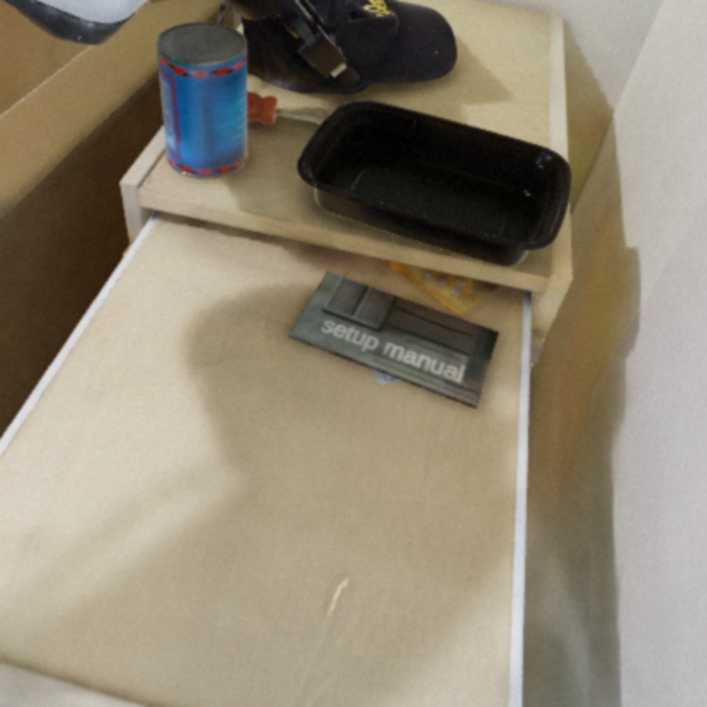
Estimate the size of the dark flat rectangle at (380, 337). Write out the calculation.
Physical size ≈ 15.2 cm
Edges: (303, 310), (486, 375)
Apparent size = √((486 − 303)² + (375 − 310)²) = 194 px
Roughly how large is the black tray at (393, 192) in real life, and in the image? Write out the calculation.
Physical size ≈ 22.3 cm
Edges: (308, 143), (564, 218)
Apparent size = √((564 − 308)² + (218 − 143)²) = 267 px
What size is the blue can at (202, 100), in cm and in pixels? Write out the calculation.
Physical size ≈ 13.3 cm
Edges: (202, 21), (202, 178)
Apparent size = 178 − 21 = 157 px
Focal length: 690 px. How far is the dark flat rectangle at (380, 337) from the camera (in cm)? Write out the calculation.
Depth = focal length × physical size ÷ apparent size = 690 × 15.2 ÷ 194 = 54.1 cm
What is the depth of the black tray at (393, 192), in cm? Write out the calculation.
Depth = focal length × physical size ÷ apparent size = 690 × 22.3 ÷ 267 = 57.6 cm
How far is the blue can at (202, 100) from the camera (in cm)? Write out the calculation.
Depth = focal length × physical size ÷ apparent size = 690 × 13.3 ÷ 157 = 58.5 cm
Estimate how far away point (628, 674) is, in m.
0.478
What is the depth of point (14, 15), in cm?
97.5
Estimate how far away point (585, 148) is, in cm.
105.6
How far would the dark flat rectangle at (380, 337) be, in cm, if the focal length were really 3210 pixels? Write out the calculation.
Depth = focal length × physical size ÷ apparent size = 3210 × 15.2 ÷ 194 = 251.5 cm
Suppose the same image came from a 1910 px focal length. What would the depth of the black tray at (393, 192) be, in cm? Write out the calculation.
Depth = focal length × physical size ÷ apparent size = 1910 × 22.3 ÷ 267 = 159.5 cm
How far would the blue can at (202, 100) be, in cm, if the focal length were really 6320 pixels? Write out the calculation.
Depth = focal length × physical size ÷ apparent size = 6320 × 13.3 ÷ 157 = 535.4 cm
